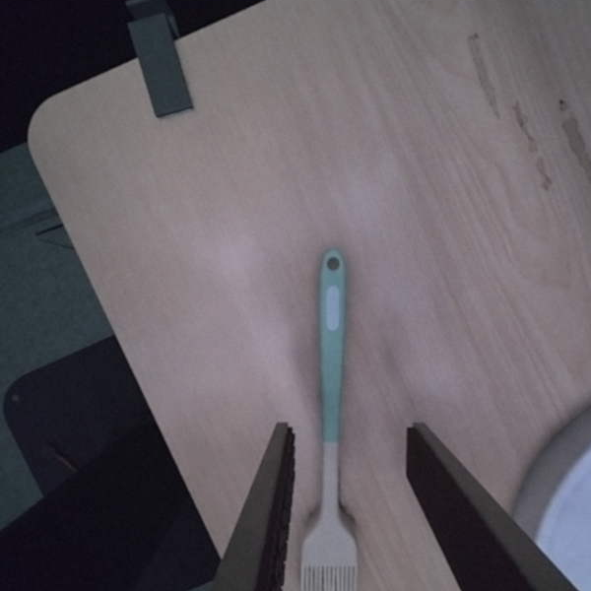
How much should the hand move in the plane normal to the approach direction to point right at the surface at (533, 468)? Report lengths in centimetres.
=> 11.5 centimetres to the right / 4.3 centimetres down
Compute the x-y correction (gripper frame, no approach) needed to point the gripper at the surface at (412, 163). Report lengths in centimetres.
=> 4.1 centimetres to the right / 13.4 centimetres up
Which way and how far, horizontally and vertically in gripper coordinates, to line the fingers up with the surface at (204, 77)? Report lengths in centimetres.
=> 7.6 centimetres to the left / 18.1 centimetres up
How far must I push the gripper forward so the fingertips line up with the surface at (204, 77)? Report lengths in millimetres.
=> roughly 36 millimetres
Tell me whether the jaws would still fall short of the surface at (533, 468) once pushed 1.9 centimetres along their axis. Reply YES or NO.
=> YES
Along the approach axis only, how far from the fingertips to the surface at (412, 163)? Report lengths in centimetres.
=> roughly 3.7 centimetres
